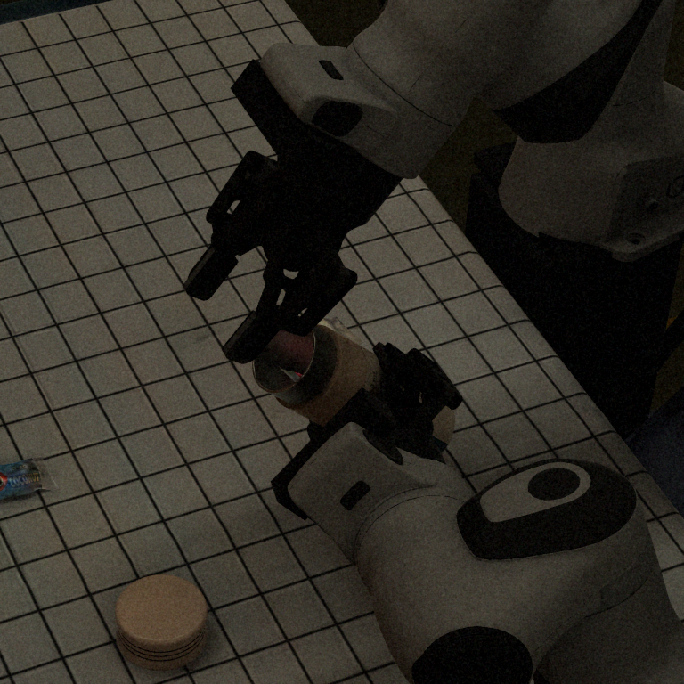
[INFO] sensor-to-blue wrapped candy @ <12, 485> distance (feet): 5
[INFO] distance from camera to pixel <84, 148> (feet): 6
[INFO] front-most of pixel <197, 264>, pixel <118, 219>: pixel <197, 264>
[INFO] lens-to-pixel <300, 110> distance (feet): 4
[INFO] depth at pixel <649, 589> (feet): 4
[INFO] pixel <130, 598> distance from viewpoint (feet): 5
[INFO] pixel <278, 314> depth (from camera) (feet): 5
